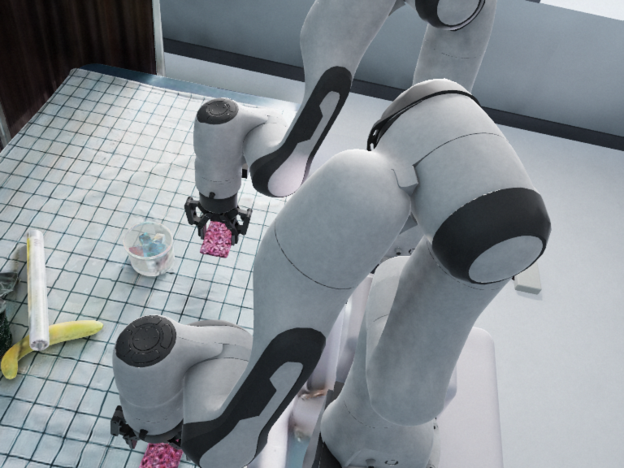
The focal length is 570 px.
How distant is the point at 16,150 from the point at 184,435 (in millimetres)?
1054

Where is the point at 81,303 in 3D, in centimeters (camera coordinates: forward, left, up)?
(114.8, 46.6, -14.1)

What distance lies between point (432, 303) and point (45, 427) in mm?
720

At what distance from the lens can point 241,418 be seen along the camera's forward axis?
610 mm

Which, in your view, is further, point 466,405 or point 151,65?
point 151,65

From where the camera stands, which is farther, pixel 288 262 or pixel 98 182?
pixel 98 182

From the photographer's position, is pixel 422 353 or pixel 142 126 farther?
pixel 142 126

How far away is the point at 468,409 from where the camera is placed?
1511mm

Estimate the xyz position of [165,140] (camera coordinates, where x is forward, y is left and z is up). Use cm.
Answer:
(151.4, 39.1, 25.0)

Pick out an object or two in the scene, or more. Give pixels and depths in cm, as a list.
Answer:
- clear round tub [140,266]: 118.9 cm
- yellow banana [68,327]: 107.3 cm

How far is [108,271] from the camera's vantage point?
1.21m

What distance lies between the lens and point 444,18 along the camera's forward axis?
2.742 ft

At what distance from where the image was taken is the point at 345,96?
914 mm

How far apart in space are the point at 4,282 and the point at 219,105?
0.57 meters

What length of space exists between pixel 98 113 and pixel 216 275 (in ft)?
2.09

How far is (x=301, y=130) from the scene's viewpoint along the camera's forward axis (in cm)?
92.0

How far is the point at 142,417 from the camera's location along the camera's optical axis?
0.72 m

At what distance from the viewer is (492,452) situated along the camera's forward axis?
4.722 ft
